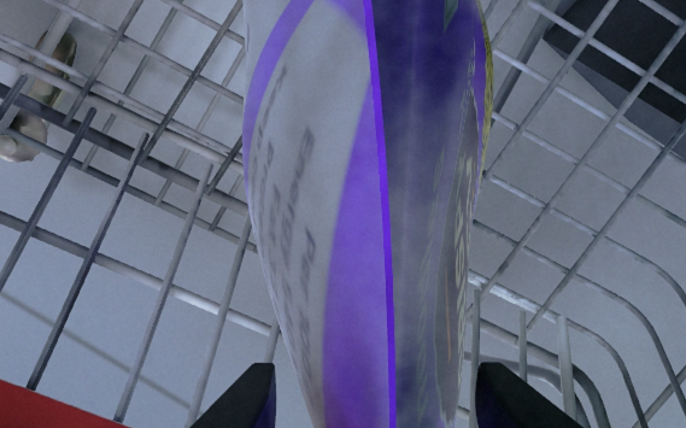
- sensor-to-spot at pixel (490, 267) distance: 0.941 m
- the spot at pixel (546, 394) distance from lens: 1.021 m
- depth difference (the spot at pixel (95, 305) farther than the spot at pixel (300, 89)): 0.744 m
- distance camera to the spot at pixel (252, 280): 0.919 m
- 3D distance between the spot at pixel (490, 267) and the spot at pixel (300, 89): 0.797 m
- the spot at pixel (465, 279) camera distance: 0.191 m
